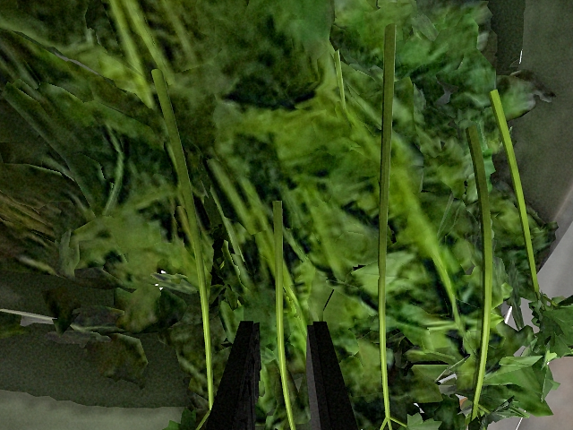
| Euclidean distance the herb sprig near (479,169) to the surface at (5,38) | 19.8 cm |
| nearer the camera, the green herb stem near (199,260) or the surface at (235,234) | the green herb stem near (199,260) |
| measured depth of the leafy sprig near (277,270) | 9.9 cm |
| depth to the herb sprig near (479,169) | 9.9 cm |
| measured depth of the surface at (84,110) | 9.2 cm |
